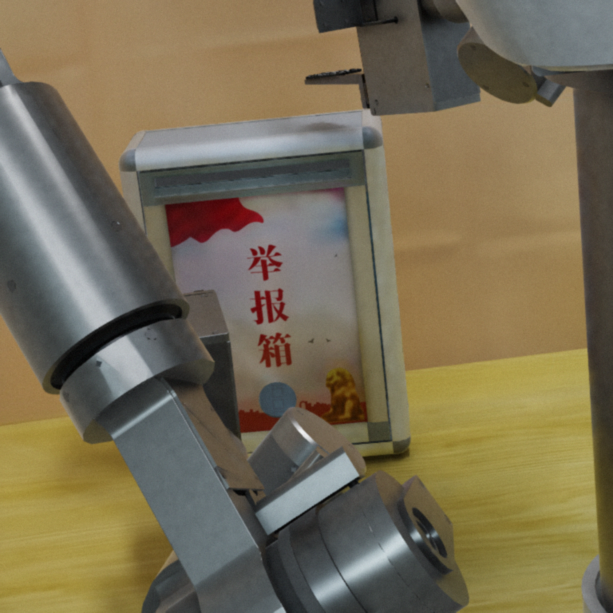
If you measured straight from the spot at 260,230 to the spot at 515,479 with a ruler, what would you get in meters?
0.29m
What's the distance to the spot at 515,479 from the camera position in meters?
1.36m
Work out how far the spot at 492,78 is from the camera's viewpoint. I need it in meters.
1.07m
